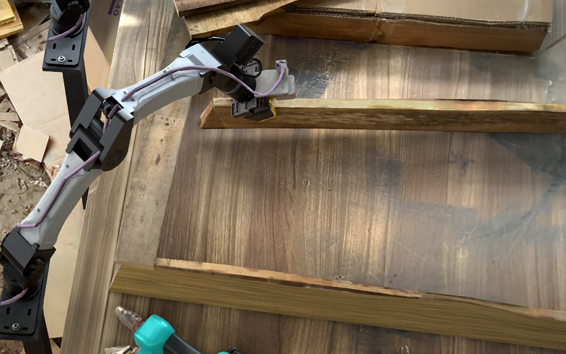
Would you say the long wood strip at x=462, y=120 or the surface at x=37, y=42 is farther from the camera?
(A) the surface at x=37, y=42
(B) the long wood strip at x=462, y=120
A
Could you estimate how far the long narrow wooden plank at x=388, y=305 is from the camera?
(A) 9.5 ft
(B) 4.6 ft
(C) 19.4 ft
A
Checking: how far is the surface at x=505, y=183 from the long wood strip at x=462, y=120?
0.5 ft
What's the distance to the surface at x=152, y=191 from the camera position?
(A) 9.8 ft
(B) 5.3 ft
A
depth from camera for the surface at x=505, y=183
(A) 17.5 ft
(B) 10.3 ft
B
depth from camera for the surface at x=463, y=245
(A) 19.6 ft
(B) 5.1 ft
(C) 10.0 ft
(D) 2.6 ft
C
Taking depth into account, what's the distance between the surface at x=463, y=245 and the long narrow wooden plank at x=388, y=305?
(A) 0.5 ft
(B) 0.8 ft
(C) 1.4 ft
B
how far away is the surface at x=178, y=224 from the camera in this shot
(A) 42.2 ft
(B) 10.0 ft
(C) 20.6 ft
B
